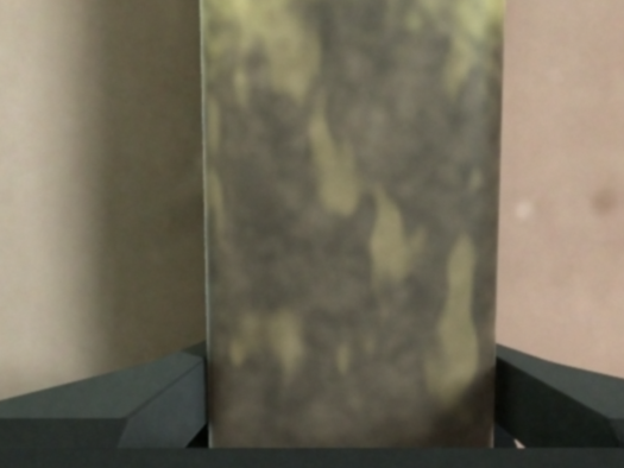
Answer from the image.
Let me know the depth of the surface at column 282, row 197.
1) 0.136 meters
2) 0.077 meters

1

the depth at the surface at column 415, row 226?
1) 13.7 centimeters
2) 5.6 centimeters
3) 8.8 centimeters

1

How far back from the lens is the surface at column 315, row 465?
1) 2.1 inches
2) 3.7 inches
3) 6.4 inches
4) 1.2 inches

2

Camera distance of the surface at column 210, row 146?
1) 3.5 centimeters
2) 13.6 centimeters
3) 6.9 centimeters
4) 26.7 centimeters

2

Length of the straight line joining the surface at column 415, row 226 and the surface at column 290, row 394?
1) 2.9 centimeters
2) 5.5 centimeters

1

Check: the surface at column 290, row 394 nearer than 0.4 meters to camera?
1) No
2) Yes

2

